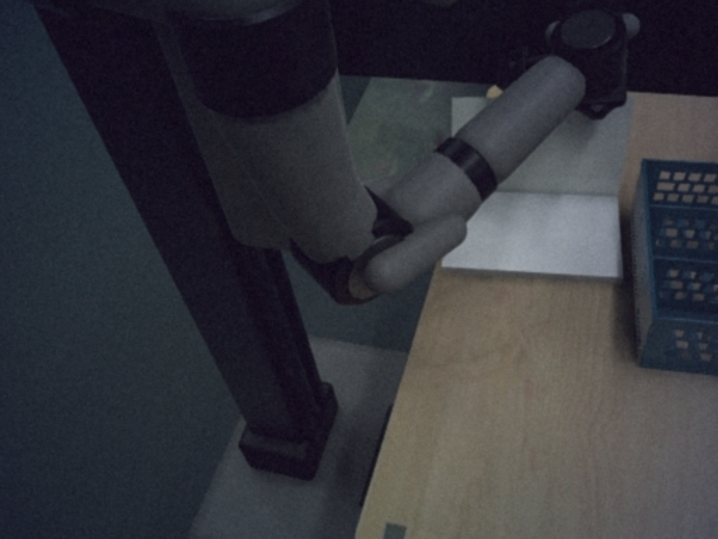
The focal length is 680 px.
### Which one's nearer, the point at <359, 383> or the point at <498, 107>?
The point at <498, 107>.

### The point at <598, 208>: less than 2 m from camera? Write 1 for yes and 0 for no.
1

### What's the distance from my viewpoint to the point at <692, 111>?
About 1.041 m.

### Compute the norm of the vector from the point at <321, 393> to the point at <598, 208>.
About 0.549 m.

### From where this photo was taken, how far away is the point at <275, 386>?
About 1.021 m.

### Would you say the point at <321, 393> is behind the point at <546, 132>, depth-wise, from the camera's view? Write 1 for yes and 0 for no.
1

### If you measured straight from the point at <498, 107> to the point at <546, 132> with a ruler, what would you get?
About 0.049 m.

